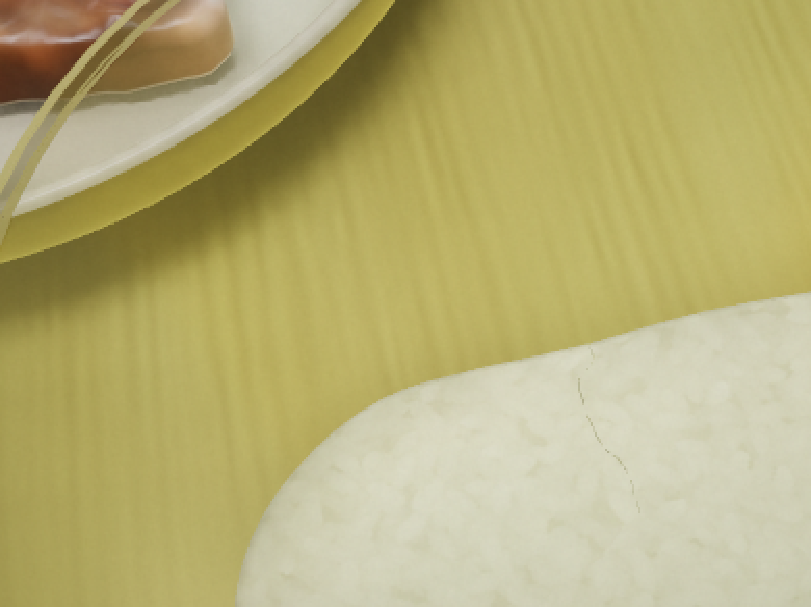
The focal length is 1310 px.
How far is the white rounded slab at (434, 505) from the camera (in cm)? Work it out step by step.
Actual size ≈ 4.6 cm
Opposite edges: (245, 553), (617, 460)
Size in the image = √((617 − 245)² + (553 − 460)²) = 383 px
Depth = focal length × actual size / size in the image = 1310 × 4.6 / 383 = 15.7 cm
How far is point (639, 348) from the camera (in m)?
0.169
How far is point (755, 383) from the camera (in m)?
0.163
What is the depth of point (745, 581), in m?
0.148
